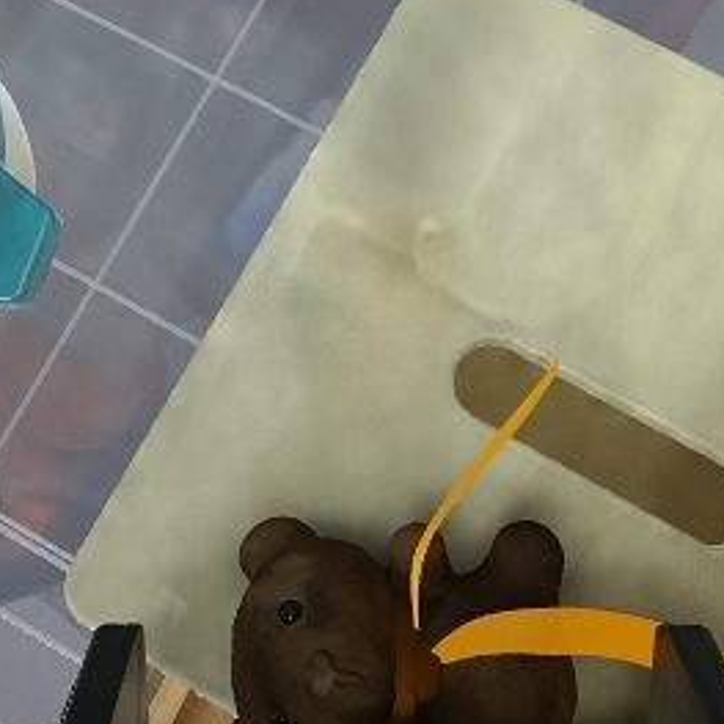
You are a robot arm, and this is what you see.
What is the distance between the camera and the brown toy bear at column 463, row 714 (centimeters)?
Approx. 16.8 cm.
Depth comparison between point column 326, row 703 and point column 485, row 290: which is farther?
Point column 485, row 290.
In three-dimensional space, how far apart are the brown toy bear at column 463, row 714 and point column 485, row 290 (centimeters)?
Approx. 7.6 cm.
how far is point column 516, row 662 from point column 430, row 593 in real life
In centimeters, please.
Approx. 1.8 cm.
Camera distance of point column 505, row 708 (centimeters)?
Approx. 16.7 cm.
